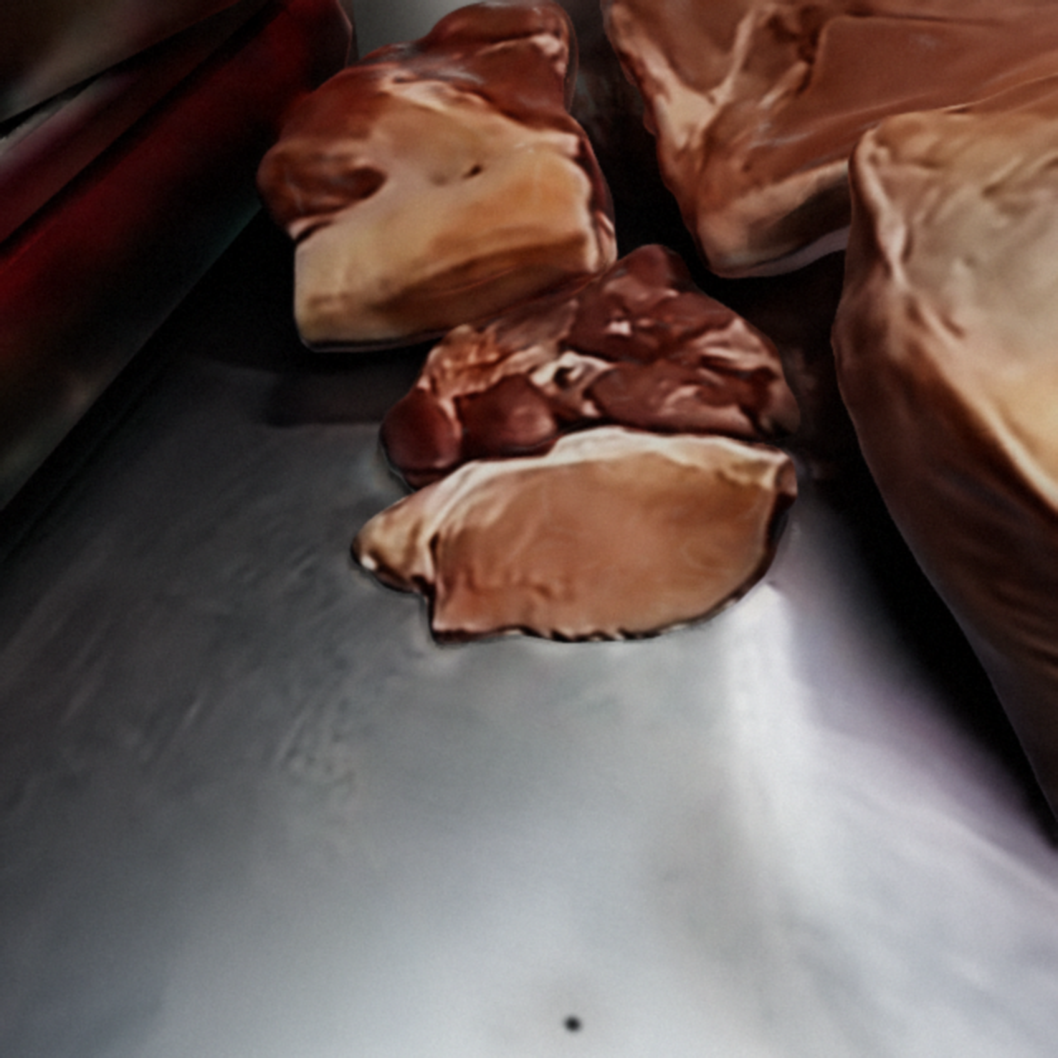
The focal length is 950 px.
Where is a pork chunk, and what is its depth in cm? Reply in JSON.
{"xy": [471, 212], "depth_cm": 31.0}
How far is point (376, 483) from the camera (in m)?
0.32
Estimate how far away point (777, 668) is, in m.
0.27
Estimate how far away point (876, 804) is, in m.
0.24
